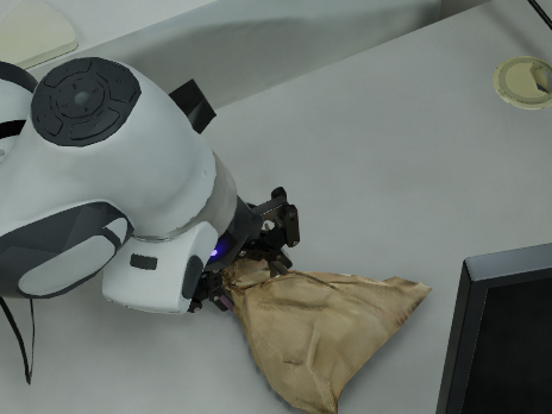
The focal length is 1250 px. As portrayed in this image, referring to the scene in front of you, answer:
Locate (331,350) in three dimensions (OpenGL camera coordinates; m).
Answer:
(0.046, -0.118, -1.028)

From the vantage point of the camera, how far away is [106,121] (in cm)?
78.2

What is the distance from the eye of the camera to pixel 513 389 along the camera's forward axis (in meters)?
0.622

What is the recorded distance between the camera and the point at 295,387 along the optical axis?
3.390 feet

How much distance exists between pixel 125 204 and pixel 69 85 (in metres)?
0.089

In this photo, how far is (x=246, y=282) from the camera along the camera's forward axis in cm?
108.3

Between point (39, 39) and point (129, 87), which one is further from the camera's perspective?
point (39, 39)

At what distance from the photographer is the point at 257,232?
3.320ft

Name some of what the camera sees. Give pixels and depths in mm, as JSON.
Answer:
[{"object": "brown crumpled paper bag", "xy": [305, 347], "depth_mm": 1028}]

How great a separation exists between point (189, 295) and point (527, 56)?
0.553 m

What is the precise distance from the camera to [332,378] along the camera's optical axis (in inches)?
40.37

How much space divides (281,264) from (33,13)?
32.1 centimetres

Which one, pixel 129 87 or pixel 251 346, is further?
pixel 251 346

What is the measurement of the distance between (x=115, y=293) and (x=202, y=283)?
0.158 meters

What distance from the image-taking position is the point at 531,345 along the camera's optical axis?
589 millimetres

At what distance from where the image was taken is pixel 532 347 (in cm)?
59.1

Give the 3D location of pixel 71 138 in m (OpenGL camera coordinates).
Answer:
(-0.127, 0.043, -0.781)

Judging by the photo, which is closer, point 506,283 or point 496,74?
point 506,283
